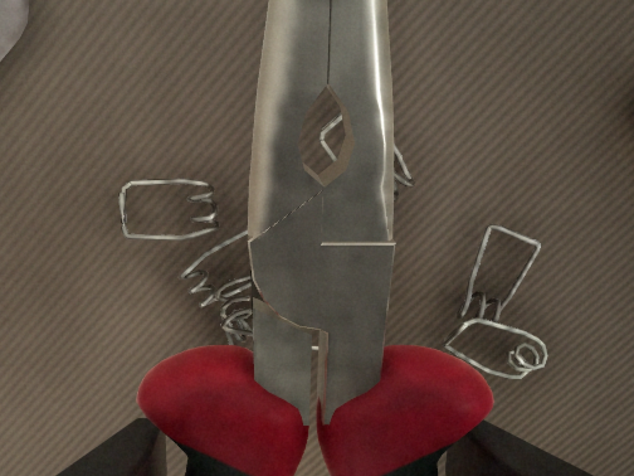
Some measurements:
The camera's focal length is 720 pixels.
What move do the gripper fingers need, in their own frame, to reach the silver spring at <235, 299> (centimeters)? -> 0.9 left, 0.9 up, 4.4 forward
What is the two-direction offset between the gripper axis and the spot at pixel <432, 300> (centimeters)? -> 3.4 right, 0.6 up
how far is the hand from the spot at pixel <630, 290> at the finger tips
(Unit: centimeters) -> 9.4
